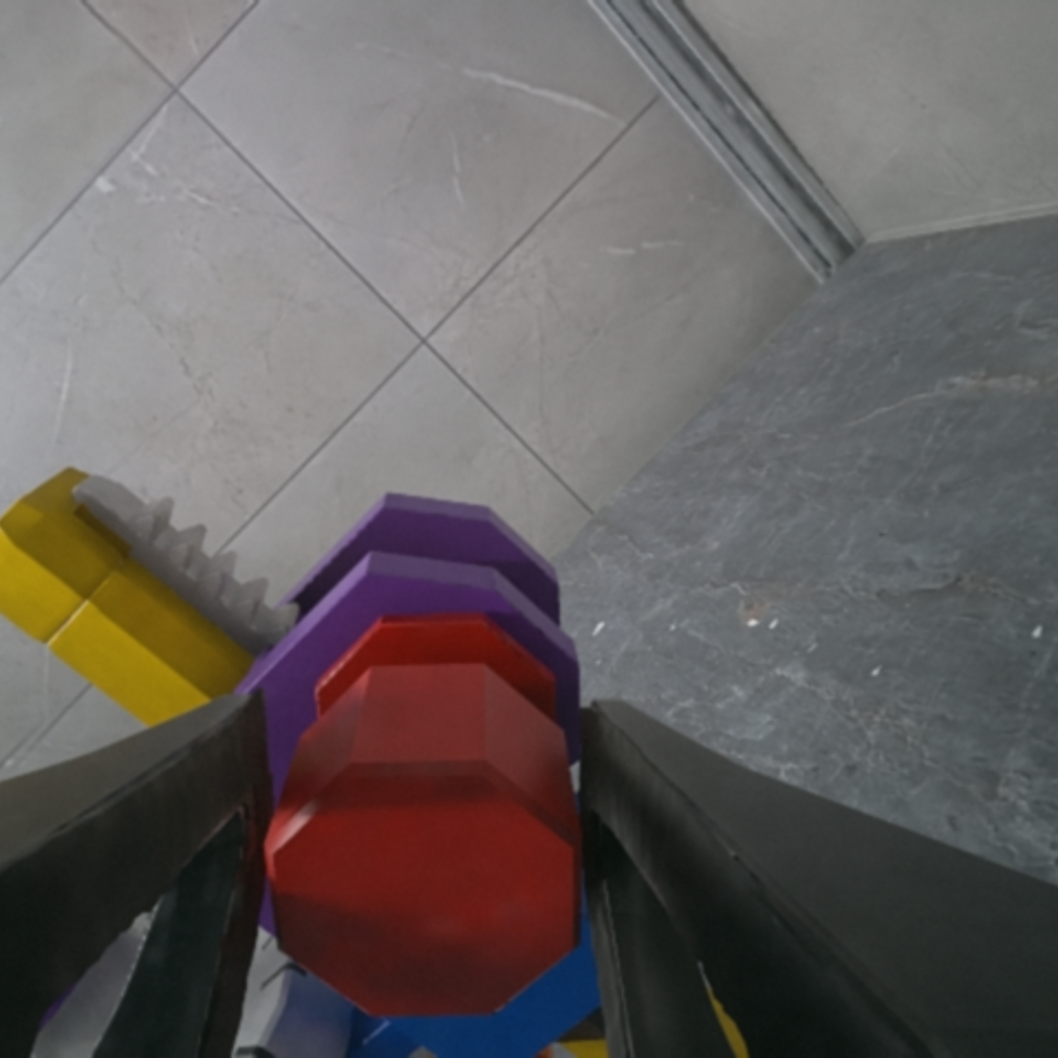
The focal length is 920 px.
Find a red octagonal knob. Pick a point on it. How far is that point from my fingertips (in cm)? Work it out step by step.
Where the fingertips would meet: at (424, 750), depth: about 10.8 cm
Red octagonal knob: at (366, 825), depth: about 9.1 cm
Ahead = object depth - fingertip depth = 9.1 - 10.8 = -1.7 cm
Right of the fingertips: about -0.5 cm
Down from the fingertips: about 0.3 cm
Distance = sqrt(ahead^2 + right^2 + down^2) = sqrt((-1.7)^2 + (-0.5)^2 + 0.3^2) = 1.8 cm
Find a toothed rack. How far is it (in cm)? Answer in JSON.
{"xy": [60, 545], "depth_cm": 12.7}
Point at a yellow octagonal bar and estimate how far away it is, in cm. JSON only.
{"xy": [120, 646], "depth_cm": 13.3}
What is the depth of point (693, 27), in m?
0.691
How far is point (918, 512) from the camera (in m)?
0.396
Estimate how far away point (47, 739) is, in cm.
76.3
